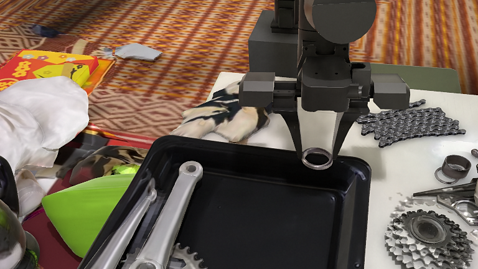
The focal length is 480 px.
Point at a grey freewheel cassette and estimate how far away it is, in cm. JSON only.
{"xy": [427, 248], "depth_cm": 52.2}
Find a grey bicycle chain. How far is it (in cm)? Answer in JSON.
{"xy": [389, 131], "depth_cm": 71.3}
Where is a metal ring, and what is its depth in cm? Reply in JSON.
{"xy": [312, 165], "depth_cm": 57.3}
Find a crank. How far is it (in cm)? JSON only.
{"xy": [107, 261], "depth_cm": 52.8}
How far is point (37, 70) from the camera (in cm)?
144.4
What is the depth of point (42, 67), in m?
1.454
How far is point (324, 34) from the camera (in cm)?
43.4
